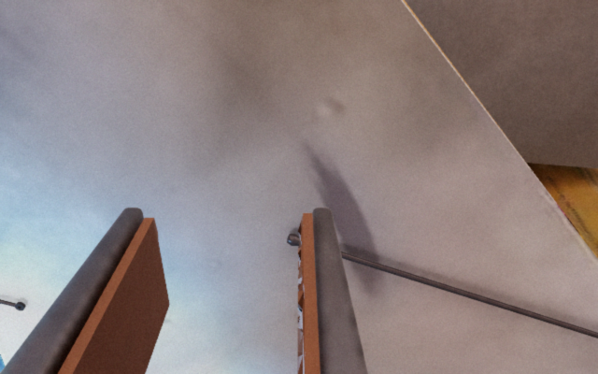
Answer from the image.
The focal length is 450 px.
Please check if the fingers are aligned to the spot at pixel (46, 66) within 2.5 cm.
no
What distance lies between the long thin black rod near (581, 330) and the tips of the gripper, in centimeters? Round it.
around 13 cm
Operator question: how far should I jog the arm left/right and up/down to center on the spot at pixel (10, 41), in centimeters? Round it.
6 cm to the left, 4 cm up
What is the depth gap between the gripper fingertips and the spot at pixel (430, 141), along the approach direction only, in centimeters? Round it.
around 3 cm
Report the depth value at the spot at pixel (10, 41). Report lengths in centimeters. Round it.
around 11 cm
What distance along the pointing axis separates the jaws from the spot at pixel (46, 66), in centimeters? Round it.
around 3 cm
What's the left-right separation from the fingertips to the spot at pixel (430, 141), in centimeters? Round it.
5 cm to the right
